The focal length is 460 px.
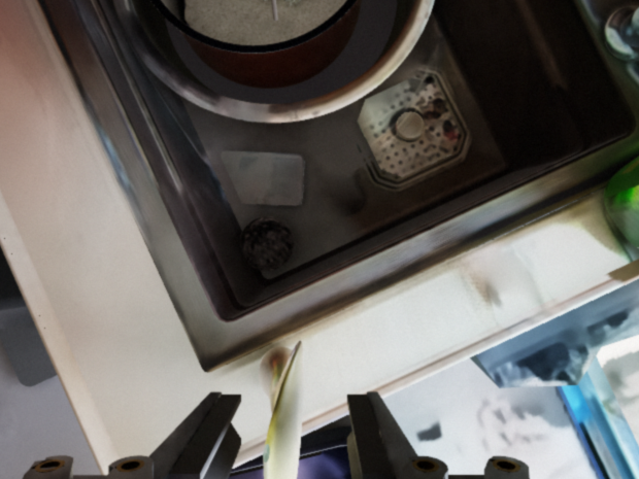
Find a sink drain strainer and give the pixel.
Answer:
(405, 131)

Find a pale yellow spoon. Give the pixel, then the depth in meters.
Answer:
(279, 457), 0.142 meters

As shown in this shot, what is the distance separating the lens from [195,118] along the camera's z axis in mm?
565

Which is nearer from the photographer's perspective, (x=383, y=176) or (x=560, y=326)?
(x=560, y=326)

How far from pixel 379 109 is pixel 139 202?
330 mm

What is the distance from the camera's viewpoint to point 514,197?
35.6 centimetres

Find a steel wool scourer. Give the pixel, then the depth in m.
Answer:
[267,248], 0.528 m

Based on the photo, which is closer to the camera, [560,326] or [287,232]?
[560,326]

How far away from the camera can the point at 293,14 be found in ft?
1.79

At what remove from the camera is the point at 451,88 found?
0.57 metres

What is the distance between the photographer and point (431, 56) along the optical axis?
1.874 ft

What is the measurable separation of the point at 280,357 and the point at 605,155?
28.9cm

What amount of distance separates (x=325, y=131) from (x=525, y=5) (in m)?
0.25

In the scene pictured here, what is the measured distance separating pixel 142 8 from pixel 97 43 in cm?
18.7

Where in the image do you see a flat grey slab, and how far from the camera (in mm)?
(284, 184), 564 mm

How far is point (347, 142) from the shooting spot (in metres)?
0.57

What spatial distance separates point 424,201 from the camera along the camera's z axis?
558 millimetres

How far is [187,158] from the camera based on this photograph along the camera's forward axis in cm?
49.7

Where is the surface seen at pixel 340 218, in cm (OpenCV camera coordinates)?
(2.6, -2.5, 56.7)

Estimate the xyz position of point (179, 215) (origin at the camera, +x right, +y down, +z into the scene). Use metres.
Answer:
(-0.114, -0.019, 0.377)

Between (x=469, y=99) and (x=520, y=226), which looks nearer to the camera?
(x=520, y=226)
